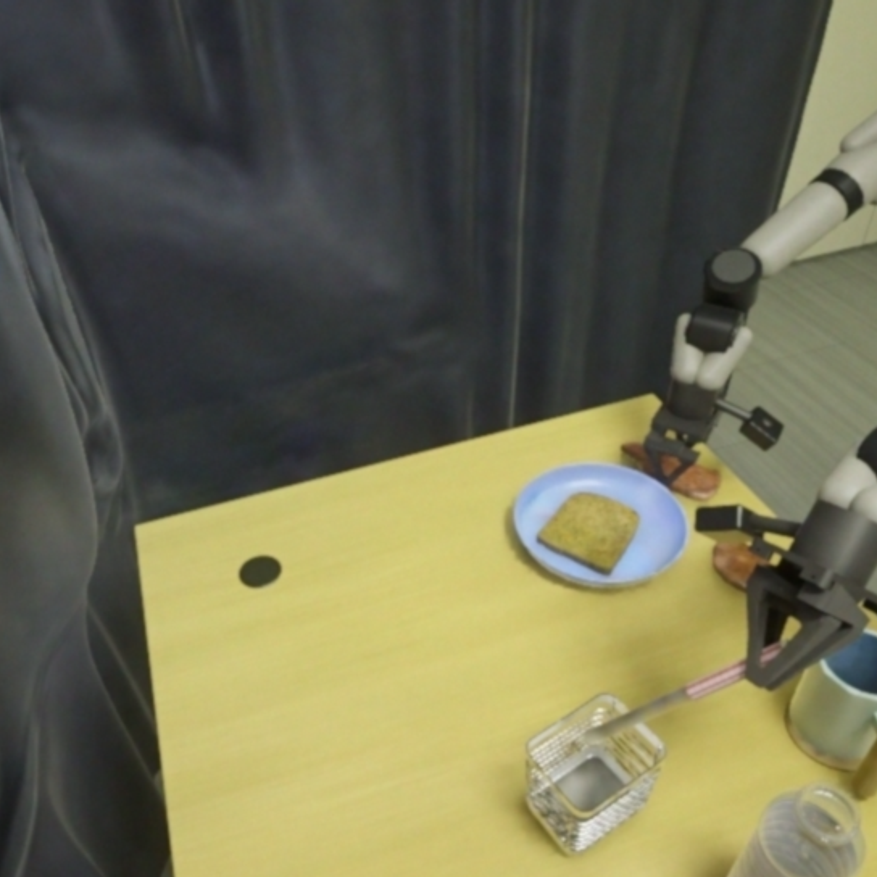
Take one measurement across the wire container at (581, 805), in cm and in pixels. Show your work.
Actual span ~ 11.9 cm
Edges: (555, 722), (629, 820)
Apparent span = sqrt((629 - 555)**2 + (820 - 722)**2) = 123 px
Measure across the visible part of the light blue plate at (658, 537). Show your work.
Actual span ~ 20.9 cm
Edges: (515, 524), (688, 524)
Apparent span = 688 - 515 = 173 px
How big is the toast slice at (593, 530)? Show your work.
Actual span ~ 10.0 cm
Edges: (556, 512), (627, 548)
Apparent span = sqrt((627 - 556)**2 + (548 - 512)**2) = 80 px
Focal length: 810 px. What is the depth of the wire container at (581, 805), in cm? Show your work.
Distance = focal length * actual span / apparent span = 810 * 11.9 / 123 = 78.4 cm
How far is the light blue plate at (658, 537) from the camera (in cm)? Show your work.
Distance = focal length * actual span / apparent span = 810 * 20.9 / 173 = 97.9 cm
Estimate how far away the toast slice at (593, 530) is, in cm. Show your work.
Distance = focal length * actual span / apparent span = 810 * 10.0 / 80 = 101.2 cm
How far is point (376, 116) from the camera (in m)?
1.39
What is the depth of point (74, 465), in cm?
98.6
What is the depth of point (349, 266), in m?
1.53
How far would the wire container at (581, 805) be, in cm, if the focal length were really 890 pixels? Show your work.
Distance = focal length * actual span / apparent span = 890 * 11.9 / 123 = 86.1 cm
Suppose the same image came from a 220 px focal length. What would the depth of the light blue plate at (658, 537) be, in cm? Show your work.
Distance = focal length * actual span / apparent span = 220 * 20.9 / 173 = 26.6 cm
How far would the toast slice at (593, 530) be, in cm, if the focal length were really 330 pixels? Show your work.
Distance = focal length * actual span / apparent span = 330 * 10.0 / 80 = 41.2 cm
